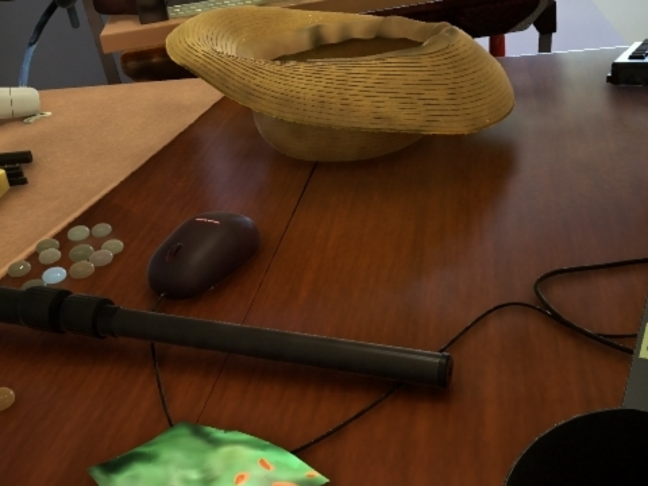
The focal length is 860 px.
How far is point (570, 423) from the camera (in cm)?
31.6
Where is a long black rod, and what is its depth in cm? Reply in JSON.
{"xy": [115, 321], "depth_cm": 54.4}
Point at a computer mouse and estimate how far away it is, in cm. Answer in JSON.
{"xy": [184, 257], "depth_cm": 60.6}
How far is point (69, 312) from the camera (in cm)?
55.1
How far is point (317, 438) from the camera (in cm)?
44.9
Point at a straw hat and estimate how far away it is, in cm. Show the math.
Location: (448, 76)
Edge pixels: (198, 76), (515, 100)
Size in the image = sqrt((515 - 198)^2 + (100 - 76)^2) = 318 px
Physical size: about 27.9 cm
Depth = focal length * physical size / size in the image = 860 * 27.9 / 318 = 75.5 cm
